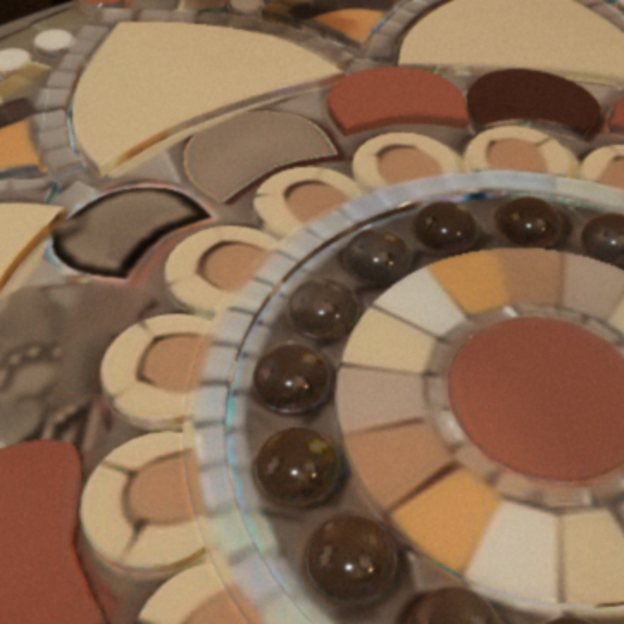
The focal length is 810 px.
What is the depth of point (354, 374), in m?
0.195
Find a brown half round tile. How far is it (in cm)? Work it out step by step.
Pixel: (535, 100)
Opposite edges: (465, 101), (599, 105)
Span in the image = √((599 - 465)² + (105 - 101)²) = 134 px
Real span ≈ 4.6 cm
Depth = focal length · real span / span in the image = 810 · 4.6 / 134 = 27.8 cm
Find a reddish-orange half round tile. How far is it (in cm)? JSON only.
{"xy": [2, 511], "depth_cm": 16.7}
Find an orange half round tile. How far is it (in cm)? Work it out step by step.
Pixel: (366, 99)
Opposite edges: (327, 104), (461, 94)
Span in the image = √((461 - 327)² + (104 - 94)²) = 134 px
Real span ≈ 4.6 cm
Depth = focal length · real span / span in the image = 810 · 4.6 / 134 = 27.8 cm
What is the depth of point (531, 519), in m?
0.172
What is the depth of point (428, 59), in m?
0.289
